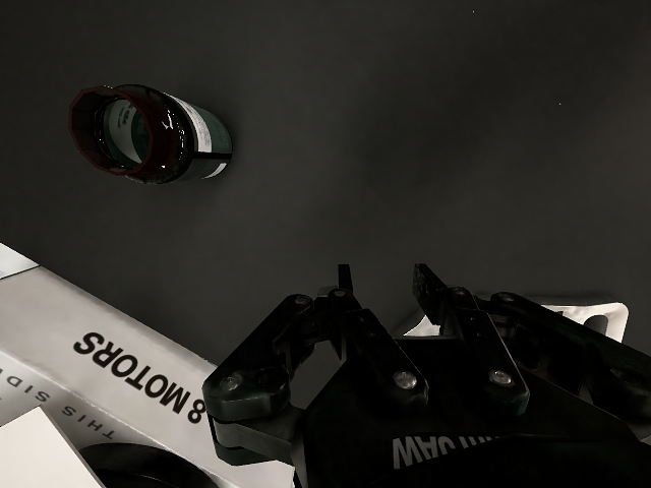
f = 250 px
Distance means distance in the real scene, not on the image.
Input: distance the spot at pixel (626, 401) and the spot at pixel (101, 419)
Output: 38.2 centimetres
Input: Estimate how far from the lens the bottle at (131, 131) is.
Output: 20.2 centimetres
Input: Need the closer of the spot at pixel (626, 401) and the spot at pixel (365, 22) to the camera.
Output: the spot at pixel (626, 401)
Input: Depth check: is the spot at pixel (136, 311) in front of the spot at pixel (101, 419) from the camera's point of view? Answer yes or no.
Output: no
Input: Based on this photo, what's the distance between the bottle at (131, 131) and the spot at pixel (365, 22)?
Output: 21.9 centimetres
